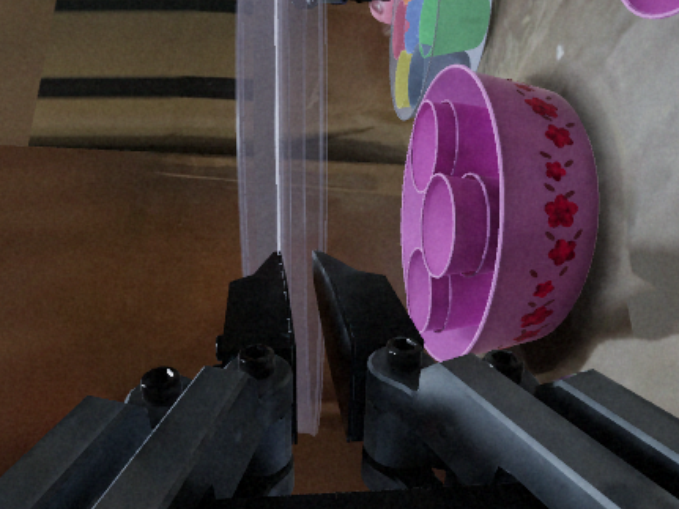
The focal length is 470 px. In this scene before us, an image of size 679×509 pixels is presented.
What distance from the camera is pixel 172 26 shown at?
747 mm

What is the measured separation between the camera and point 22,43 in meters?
0.708

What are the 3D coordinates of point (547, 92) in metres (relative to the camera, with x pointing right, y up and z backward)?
(0.153, 0.120, -0.379)

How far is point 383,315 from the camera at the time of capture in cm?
8.5

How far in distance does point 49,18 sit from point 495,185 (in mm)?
762

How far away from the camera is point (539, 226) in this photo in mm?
322

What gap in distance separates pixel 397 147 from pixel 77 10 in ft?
1.831

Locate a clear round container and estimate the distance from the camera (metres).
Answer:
[454, 41], 0.509 metres

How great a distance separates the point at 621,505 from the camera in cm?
4.0

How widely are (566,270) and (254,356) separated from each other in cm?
31.6

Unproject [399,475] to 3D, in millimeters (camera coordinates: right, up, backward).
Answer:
(9, -33, -71)

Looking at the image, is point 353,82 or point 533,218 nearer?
point 533,218

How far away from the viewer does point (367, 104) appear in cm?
72.9

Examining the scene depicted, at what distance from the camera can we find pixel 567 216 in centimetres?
32.8

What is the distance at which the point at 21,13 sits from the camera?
729 mm

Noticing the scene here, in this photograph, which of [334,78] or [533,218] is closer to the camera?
[533,218]

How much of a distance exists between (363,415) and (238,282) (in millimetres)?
36

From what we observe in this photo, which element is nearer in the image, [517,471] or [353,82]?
[517,471]

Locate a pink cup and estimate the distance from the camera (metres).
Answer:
[441,216], 0.409 metres
